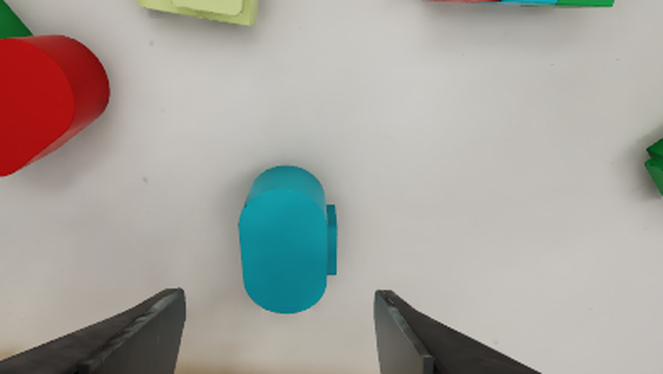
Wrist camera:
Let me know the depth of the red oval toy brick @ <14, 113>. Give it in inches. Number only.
6.3

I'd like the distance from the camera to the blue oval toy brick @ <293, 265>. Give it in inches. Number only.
7.5

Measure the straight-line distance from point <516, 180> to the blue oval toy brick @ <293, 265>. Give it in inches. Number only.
4.5

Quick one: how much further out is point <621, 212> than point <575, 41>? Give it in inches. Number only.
1.2

